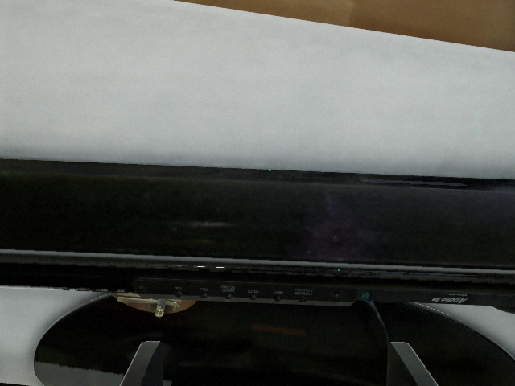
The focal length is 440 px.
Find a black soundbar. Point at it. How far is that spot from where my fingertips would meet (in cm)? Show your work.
Where the fingertips would meet: at (273, 347), depth ≈ 17.9 cm
Black soundbar: at (93, 236), depth ≈ 22.8 cm
Forward = object depth - fingertip depth = 22.8 - 17.9 = 4.9 cm
Right of the fingertips ≈ -9.1 cm
Down from the fingertips ≈ -4.0 cm
Straight-line distance = √(forward² + right² + down²) = √(4.9² + (-9.1)² + (-4.0)²) = 11.1 cm
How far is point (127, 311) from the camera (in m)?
0.324
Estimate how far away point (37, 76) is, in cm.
26.3
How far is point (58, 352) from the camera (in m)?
0.343
